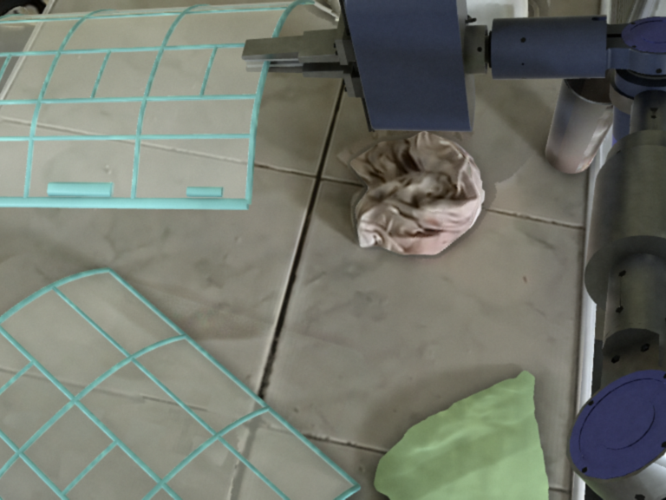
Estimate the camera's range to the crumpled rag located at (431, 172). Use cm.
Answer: about 95.8 centimeters
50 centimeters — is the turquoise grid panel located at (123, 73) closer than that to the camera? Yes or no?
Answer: no
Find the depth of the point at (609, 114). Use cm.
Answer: about 93.3 centimeters
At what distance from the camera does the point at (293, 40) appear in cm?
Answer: about 83.1 centimeters
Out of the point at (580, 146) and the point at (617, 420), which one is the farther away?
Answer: the point at (580, 146)
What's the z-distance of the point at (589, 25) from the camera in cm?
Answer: about 76.4 centimeters
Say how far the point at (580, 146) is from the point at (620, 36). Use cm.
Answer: about 20.4 centimeters
